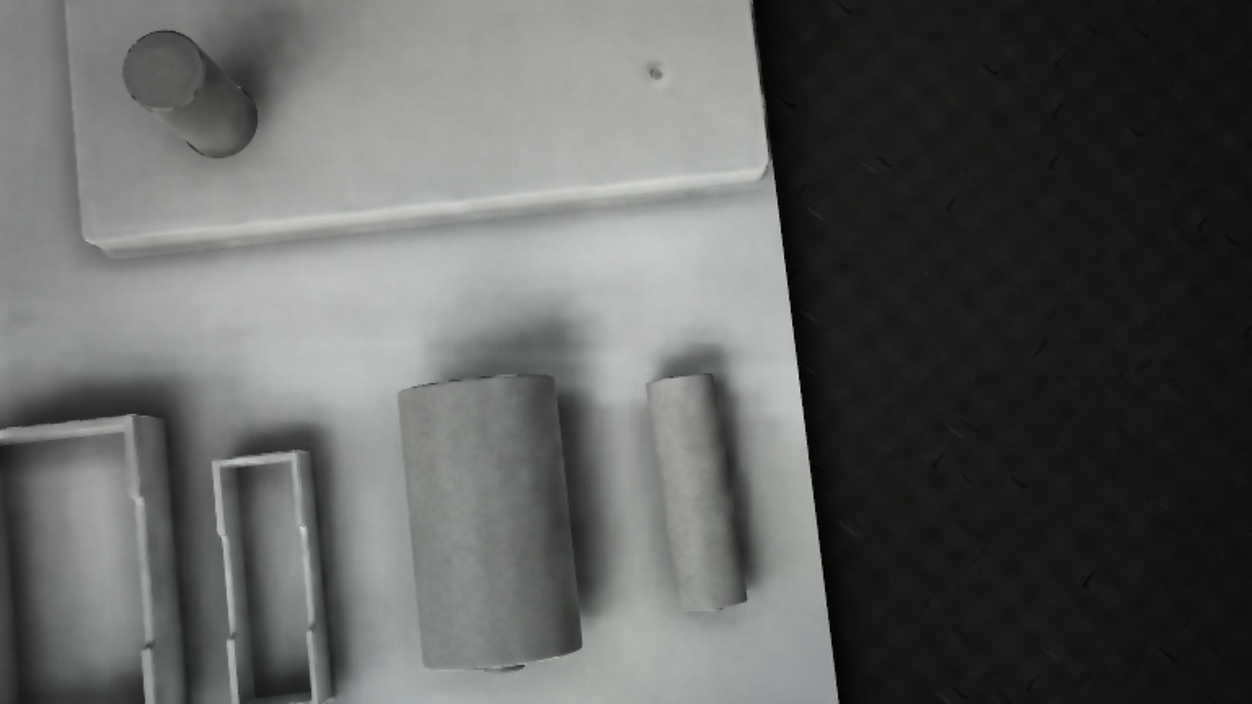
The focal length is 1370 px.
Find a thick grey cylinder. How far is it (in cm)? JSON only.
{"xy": [507, 445], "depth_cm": 27.5}
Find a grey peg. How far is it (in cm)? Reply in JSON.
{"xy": [170, 57], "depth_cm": 26.4}
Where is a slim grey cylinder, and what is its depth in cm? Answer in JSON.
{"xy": [682, 400], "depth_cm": 29.3}
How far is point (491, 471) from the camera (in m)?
0.273
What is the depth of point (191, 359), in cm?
30.9
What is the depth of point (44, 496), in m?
0.305
